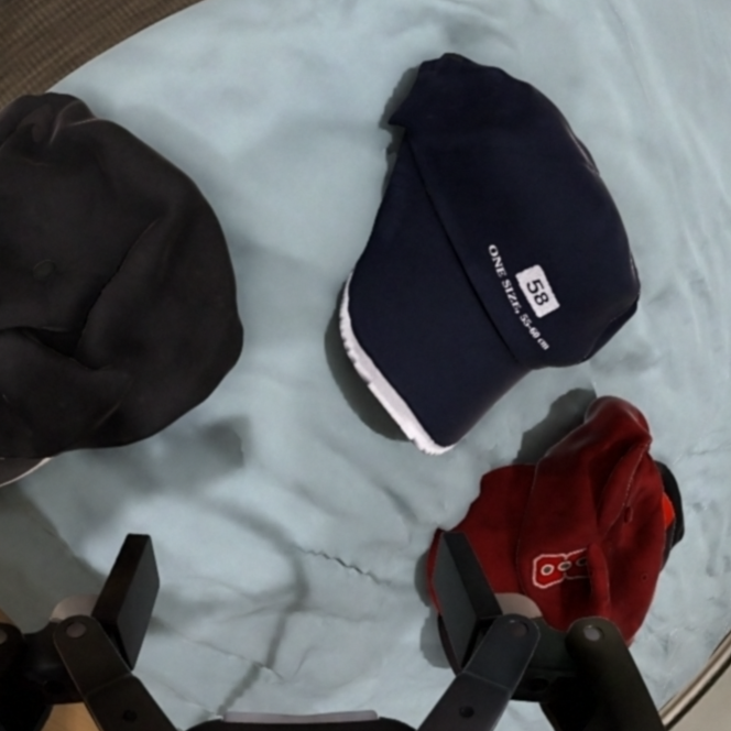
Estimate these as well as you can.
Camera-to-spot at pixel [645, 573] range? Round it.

11 inches, roughly.

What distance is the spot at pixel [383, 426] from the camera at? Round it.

It's roughly 13 inches from the lens.

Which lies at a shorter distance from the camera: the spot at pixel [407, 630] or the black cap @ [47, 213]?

The black cap @ [47, 213] is the nearer one.

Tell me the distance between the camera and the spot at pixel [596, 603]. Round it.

Around 11 inches.

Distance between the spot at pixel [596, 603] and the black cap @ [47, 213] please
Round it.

Somewhere around 16 inches.

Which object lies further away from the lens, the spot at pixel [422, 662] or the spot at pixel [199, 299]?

The spot at pixel [422, 662] lies farther out.

